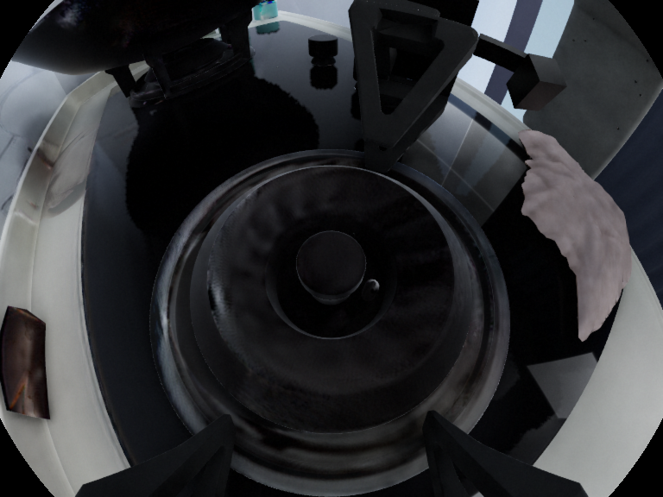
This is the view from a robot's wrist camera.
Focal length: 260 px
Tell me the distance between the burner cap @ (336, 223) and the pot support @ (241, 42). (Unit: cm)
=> That's roughly 32.0 centimetres.
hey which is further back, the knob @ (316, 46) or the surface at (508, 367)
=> The knob @ (316, 46) is further.
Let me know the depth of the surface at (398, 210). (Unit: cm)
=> 11.8 centimetres or so.
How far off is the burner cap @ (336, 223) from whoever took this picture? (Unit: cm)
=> I'd say 13.0 centimetres.
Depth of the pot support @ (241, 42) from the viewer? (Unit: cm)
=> It's about 25.5 centimetres away.
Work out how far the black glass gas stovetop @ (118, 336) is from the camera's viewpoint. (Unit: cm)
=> Looks like 11.5 centimetres.
